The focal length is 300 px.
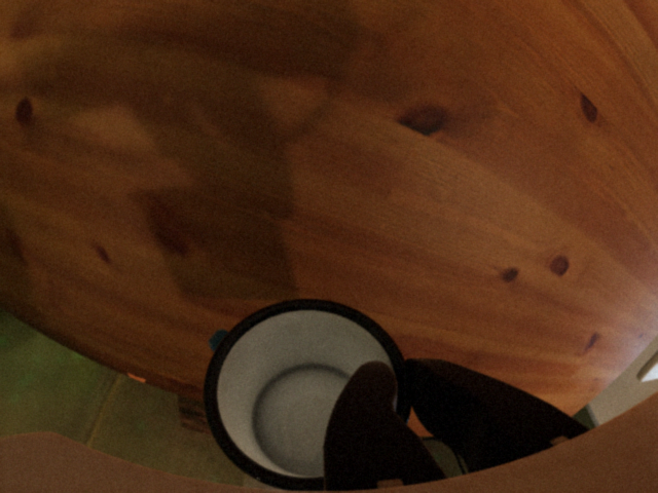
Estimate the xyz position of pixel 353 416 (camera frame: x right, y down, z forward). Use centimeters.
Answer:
(0.6, 4.5, 7.2)

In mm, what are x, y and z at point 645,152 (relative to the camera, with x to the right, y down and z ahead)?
(295, -88, 160)

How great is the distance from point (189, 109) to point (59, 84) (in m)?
0.118

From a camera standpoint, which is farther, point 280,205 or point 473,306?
point 473,306

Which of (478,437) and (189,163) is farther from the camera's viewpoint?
(189,163)

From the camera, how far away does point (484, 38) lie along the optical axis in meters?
0.134

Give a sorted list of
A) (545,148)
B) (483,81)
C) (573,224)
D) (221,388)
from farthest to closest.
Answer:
(573,224) > (545,148) > (483,81) > (221,388)

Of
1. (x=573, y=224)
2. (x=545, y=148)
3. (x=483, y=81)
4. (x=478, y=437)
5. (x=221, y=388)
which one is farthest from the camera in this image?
(x=573, y=224)

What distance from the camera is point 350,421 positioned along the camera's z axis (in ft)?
0.225

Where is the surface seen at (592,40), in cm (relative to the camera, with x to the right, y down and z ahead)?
(19.0, -14.8, 12.1)

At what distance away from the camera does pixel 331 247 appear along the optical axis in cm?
20.9

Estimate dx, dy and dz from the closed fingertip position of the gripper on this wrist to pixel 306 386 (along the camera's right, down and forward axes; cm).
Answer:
(-4.5, 3.4, 5.4)

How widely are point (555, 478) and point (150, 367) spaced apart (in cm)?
37.6

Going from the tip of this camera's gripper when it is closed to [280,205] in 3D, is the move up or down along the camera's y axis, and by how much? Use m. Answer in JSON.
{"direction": "up", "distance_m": 0.087}

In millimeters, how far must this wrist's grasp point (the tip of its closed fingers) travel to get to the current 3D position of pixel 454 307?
135

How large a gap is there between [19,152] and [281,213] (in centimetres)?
24.8

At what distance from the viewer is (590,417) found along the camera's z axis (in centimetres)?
65.5

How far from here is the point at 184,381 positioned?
0.305 m

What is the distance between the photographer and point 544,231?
0.672ft

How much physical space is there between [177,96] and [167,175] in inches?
2.10

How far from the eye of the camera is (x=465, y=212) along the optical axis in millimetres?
196

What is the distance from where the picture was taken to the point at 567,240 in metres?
0.210

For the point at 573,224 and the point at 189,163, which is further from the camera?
the point at 573,224

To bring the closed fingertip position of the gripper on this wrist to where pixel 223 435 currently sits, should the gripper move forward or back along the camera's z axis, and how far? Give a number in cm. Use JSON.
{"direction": "back", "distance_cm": 3.5}

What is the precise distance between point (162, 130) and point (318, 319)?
14.9cm

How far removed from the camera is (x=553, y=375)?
0.335 m

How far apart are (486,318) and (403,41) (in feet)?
0.795
